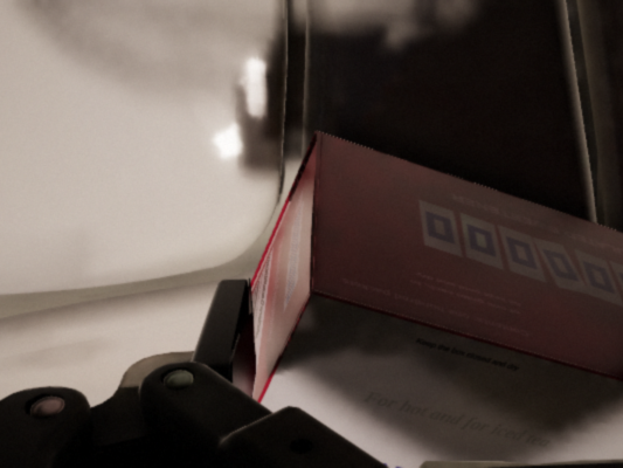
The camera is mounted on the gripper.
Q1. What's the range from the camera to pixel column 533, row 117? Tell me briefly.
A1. 8.0 in from the camera.

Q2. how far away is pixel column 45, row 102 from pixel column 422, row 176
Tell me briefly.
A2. Roughly 4.2 in in a straight line.

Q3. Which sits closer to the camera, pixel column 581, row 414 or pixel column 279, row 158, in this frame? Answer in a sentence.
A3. That would be pixel column 581, row 414.

